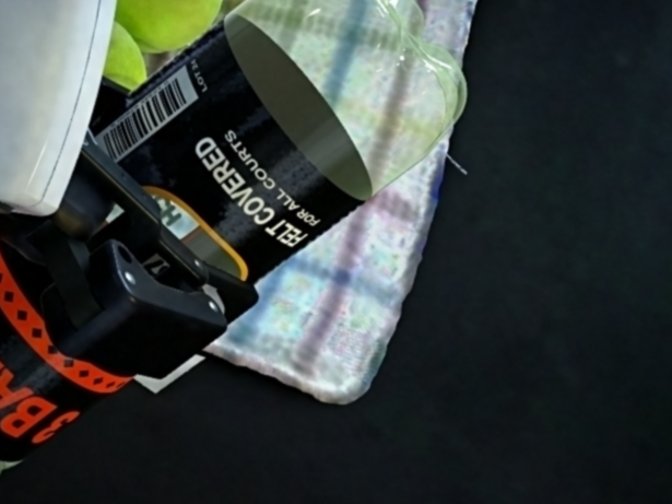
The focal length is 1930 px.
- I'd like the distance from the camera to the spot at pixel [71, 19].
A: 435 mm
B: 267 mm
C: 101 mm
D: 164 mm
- A
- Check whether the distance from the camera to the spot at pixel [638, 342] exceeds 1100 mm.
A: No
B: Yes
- A
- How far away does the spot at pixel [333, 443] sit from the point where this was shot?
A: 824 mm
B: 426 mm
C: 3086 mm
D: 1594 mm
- A
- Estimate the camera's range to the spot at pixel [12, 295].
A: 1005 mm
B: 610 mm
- B
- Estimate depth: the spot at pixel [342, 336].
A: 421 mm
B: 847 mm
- B
